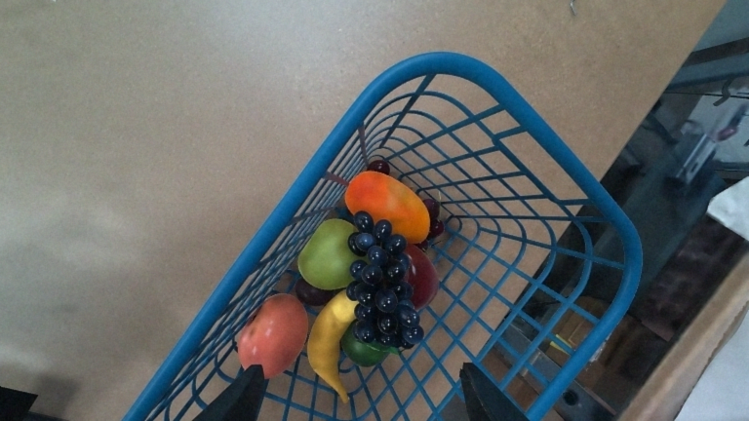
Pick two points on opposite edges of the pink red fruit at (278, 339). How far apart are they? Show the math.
Actual size ~ 6.0 cm
Edges: (248, 319), (299, 353)
Size in pixels = sqrt((299 - 248)**2 + (353 - 319)**2) = 61 px
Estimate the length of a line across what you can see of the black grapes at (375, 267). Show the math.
Actual size ~ 12.7 cm
Edges: (365, 211), (392, 353)
Size in pixels = sqrt((392 - 365)**2 + (353 - 211)**2) = 145 px
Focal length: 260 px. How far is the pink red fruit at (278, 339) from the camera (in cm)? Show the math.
Distance = focal length * actual size / size in pixels = 260 * 6.0 / 61 = 25.6 cm
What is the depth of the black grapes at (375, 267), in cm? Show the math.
Distance = focal length * actual size / size in pixels = 260 * 12.7 / 145 = 22.8 cm
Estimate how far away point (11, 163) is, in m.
0.235
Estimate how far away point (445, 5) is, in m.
0.287
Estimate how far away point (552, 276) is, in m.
1.667
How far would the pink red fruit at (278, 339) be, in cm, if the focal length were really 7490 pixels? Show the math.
Distance = focal length * actual size / size in pixels = 7490 * 6.0 / 61 = 736.7 cm
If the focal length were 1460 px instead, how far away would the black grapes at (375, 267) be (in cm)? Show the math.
Distance = focal length * actual size / size in pixels = 1460 * 12.7 / 145 = 127.9 cm
